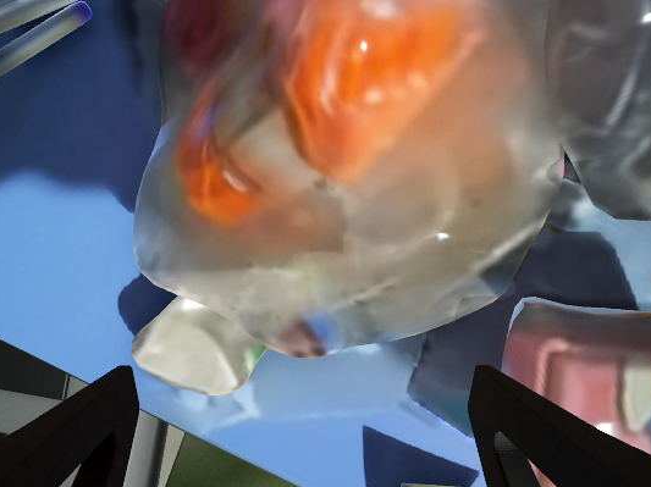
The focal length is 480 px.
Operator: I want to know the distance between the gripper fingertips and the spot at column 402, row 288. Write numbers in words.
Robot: seven centimetres
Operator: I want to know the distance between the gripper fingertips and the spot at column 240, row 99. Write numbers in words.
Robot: eight centimetres
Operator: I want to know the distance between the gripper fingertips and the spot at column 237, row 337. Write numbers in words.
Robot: ten centimetres
